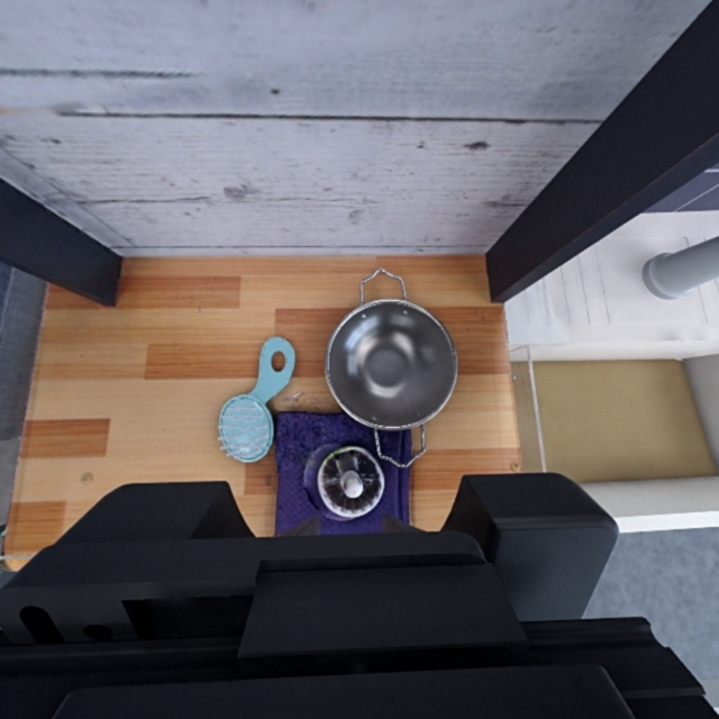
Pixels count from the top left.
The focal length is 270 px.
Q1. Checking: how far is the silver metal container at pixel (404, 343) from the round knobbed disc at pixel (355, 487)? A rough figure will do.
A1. 0.12 meters

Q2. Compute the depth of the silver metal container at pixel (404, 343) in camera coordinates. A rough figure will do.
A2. 0.23 meters

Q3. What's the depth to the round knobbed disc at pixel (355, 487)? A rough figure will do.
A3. 0.17 meters

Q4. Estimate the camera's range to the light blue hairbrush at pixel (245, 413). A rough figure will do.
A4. 0.21 meters

